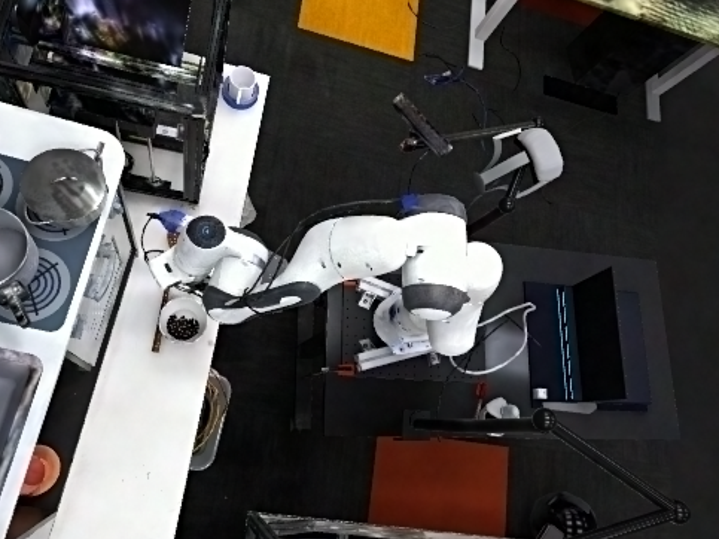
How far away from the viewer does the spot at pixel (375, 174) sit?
Depth: 2.68 meters.
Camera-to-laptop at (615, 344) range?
Roughly 1.55 meters.
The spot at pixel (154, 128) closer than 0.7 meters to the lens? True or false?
false
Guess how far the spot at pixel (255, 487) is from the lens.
Roughly 2.18 meters from the viewpoint.
